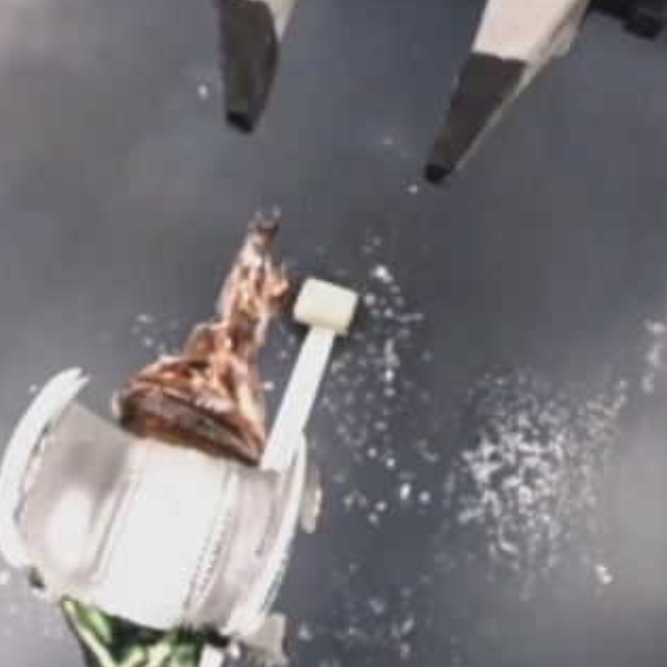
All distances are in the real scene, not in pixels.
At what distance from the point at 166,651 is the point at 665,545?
22.2 cm

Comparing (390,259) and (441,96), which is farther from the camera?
(441,96)

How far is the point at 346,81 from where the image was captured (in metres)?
0.344

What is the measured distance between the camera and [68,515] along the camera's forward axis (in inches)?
2.90

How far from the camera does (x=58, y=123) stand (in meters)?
0.306

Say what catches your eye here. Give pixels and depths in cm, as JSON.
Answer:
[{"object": "candy", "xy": [208, 543], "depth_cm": 7.4}]

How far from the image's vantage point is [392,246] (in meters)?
0.284

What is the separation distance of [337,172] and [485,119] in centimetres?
16.4

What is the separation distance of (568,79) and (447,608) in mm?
305

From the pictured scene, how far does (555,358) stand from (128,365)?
15.9 cm

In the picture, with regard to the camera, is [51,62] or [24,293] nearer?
[24,293]

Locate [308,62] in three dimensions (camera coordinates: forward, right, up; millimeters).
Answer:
(349, -10, 141)

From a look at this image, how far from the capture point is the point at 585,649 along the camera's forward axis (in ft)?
0.672

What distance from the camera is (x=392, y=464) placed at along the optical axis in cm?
23.2

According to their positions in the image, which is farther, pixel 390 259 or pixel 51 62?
pixel 51 62

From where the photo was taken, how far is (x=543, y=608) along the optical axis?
0.691ft

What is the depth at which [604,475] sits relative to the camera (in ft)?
0.791

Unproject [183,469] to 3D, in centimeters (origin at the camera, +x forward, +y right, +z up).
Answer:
(7.8, -1.7, -1.5)
